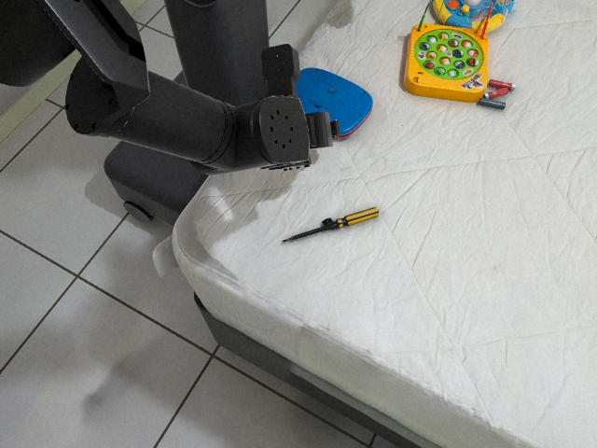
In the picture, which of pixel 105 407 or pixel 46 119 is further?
pixel 46 119

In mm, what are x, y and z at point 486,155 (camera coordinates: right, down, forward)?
(350, -128, 991)

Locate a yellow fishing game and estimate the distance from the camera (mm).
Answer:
(461, 91), 1026 mm

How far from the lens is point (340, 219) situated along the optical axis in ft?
2.98

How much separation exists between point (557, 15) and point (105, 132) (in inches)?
41.90

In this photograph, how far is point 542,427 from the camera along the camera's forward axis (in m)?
0.77

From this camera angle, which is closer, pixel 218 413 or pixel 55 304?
pixel 218 413

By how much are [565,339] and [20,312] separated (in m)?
1.40

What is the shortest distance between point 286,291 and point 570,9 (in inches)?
35.34

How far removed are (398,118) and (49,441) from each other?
1.17 metres

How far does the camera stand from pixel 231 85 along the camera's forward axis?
1.12 metres

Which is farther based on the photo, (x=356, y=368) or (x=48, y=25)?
(x=356, y=368)

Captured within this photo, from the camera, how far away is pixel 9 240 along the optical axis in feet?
5.34

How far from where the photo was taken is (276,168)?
71.7cm

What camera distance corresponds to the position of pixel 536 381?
0.80 meters

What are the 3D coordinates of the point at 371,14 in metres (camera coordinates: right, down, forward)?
(0.162, -0.462, 1.174)

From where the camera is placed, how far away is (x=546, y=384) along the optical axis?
796mm

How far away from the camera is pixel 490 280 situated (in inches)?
34.40
